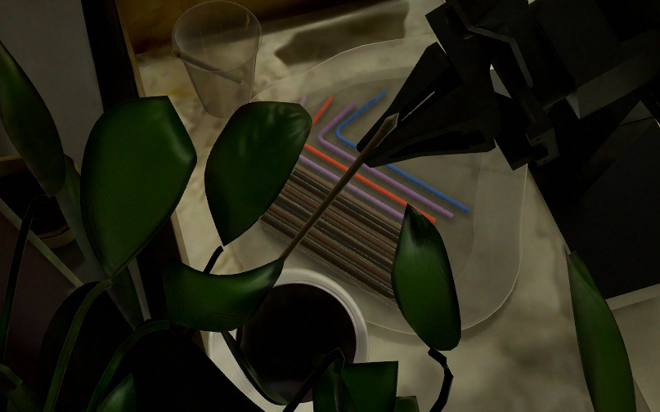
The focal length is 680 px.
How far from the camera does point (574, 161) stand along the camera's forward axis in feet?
4.501

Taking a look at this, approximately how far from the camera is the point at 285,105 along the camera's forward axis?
414mm

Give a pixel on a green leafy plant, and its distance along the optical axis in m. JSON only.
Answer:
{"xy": [123, 200], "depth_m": 0.254}

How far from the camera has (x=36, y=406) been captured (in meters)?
0.221

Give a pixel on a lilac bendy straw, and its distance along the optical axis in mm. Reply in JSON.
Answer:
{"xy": [411, 192], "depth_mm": 776}

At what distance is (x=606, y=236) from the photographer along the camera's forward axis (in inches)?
59.14

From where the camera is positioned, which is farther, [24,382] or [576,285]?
[24,382]

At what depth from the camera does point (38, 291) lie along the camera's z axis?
0.318 meters

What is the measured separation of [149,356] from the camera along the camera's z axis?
0.268 m

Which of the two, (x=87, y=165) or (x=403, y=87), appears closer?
(x=87, y=165)

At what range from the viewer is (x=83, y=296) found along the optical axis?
0.292 metres

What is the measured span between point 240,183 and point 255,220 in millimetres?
25

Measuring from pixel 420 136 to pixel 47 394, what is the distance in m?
0.237

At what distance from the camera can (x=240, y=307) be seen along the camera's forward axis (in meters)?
0.232

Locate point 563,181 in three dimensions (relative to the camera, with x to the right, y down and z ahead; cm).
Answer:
(48.9, -5.2, 143.5)

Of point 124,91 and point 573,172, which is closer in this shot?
point 124,91

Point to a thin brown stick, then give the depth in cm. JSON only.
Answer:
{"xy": [388, 124], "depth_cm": 38.8}

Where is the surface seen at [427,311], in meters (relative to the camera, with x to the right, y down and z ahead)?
(0.034, 0.037, 0.240)

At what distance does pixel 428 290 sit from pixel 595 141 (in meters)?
1.145

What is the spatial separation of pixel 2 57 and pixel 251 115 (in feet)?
0.481
